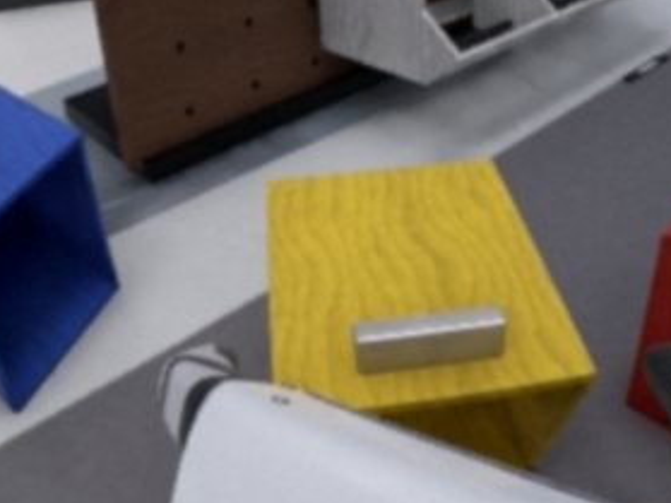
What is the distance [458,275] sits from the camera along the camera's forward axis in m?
0.203

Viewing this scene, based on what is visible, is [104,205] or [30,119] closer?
[30,119]

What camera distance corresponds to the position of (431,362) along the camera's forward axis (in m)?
0.177

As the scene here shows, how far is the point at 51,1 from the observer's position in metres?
0.620

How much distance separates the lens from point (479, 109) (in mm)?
426

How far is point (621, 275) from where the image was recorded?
11.94 inches

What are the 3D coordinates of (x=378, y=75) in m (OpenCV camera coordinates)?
(0.024, -0.101, 0.448)

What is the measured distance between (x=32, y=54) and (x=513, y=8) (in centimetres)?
34.6

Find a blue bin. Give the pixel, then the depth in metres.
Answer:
[10, 287], 0.316 metres

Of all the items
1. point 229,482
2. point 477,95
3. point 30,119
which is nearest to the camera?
point 229,482

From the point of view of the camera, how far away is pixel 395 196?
0.235 m

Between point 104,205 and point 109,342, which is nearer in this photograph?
point 109,342

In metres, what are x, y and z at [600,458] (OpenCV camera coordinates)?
(0.081, 0.067, 0.234)

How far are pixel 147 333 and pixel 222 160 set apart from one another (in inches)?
4.98

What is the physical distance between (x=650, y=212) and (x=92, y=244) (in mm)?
240

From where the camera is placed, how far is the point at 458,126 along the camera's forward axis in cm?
41.2

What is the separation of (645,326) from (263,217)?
0.601ft

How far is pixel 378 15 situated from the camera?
36.7 cm
